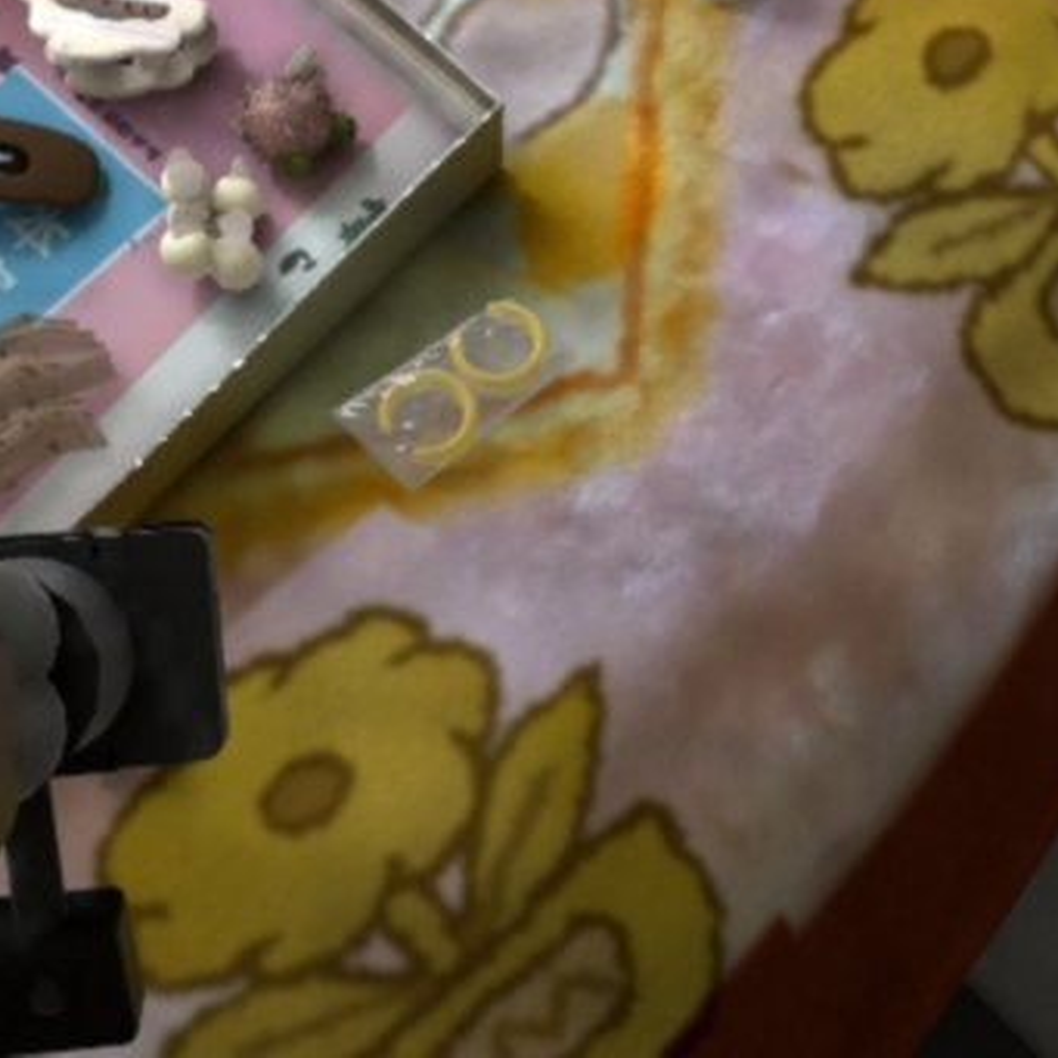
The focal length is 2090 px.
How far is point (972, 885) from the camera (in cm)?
98.9
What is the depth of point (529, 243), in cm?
81.9
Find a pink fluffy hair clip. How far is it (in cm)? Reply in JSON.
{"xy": [274, 128], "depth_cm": 79.4}
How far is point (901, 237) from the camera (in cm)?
83.4
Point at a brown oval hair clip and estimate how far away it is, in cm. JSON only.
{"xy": [66, 159], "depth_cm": 79.4}
